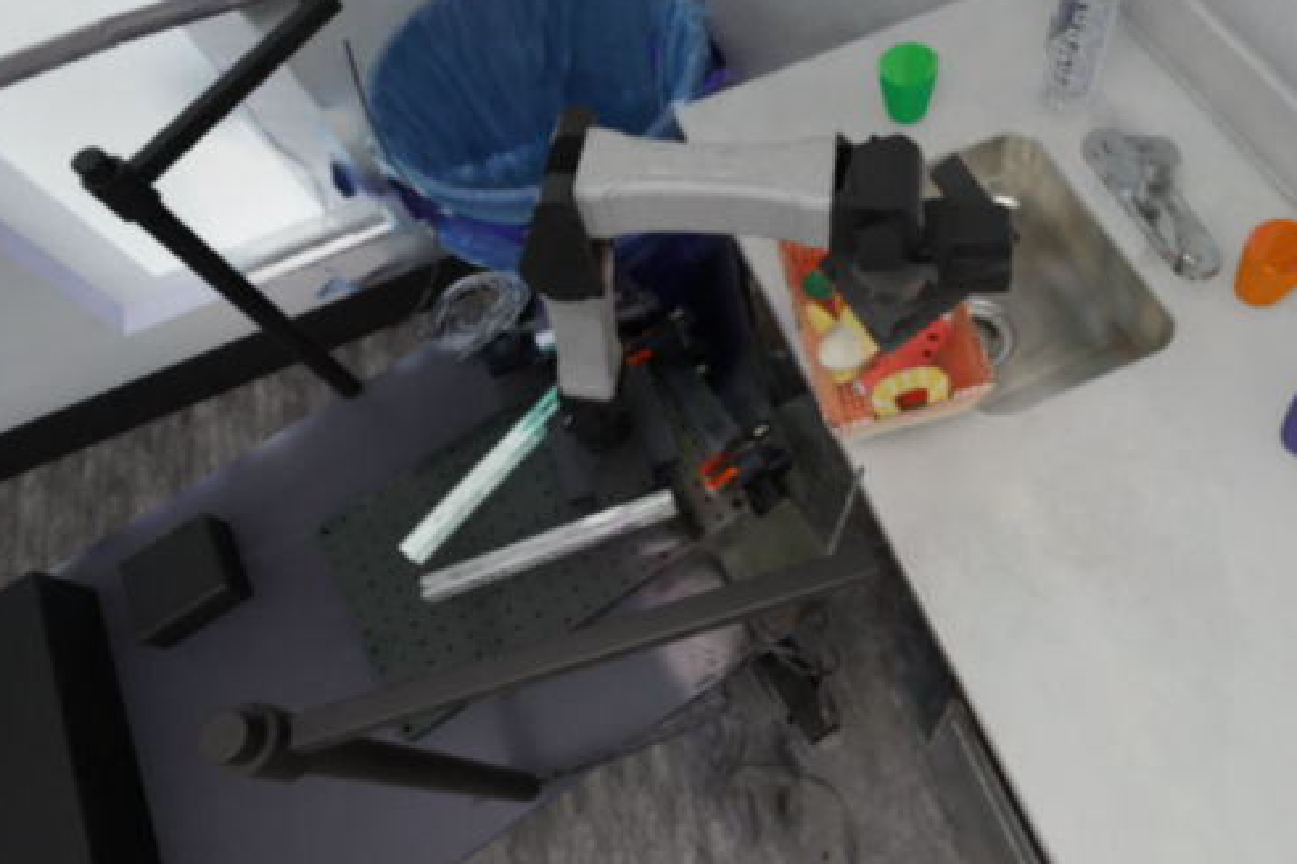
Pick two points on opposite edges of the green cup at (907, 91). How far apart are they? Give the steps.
Real size ~ 10.3 cm
Endpoints: (907, 42), (907, 124)
Size in pixels = 124 - 42 = 82 px
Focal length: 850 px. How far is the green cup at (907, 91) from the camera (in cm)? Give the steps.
Depth = focal length * real size / size in pixels = 850 * 10.3 / 82 = 106.8 cm
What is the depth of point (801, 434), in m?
1.935
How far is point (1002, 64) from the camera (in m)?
1.181
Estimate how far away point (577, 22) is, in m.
1.556
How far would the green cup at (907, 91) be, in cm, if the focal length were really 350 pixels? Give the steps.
Depth = focal length * real size / size in pixels = 350 * 10.3 / 82 = 44.0 cm
